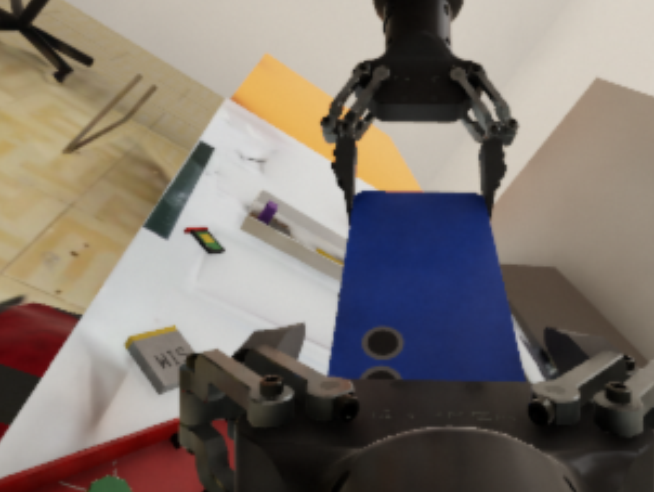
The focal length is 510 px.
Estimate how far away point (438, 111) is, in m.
0.349
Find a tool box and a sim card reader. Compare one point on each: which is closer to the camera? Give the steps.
Tool box: pixel (304, 241), depth: about 63.8 cm
Sim card reader: pixel (159, 354), depth: about 33.9 cm
Depths: 33.9 < 63.8
Answer: sim card reader
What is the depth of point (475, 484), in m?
0.071
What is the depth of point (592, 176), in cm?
91.8
